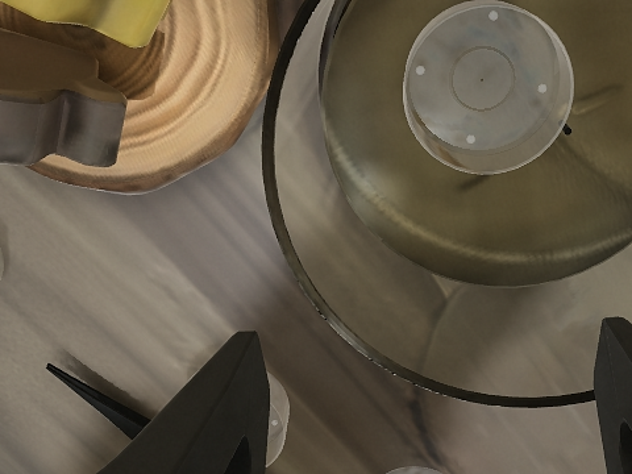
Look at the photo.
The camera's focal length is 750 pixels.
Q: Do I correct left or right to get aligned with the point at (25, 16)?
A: left
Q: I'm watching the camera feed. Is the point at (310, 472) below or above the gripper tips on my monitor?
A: below
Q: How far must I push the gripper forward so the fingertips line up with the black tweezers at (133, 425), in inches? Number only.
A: 3.3
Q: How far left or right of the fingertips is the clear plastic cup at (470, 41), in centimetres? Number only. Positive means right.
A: 1.2
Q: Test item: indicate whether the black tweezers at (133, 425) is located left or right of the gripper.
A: left
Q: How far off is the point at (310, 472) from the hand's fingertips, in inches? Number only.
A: 6.9
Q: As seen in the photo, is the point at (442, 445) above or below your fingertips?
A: below
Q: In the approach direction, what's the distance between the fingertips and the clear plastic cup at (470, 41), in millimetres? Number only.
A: 84
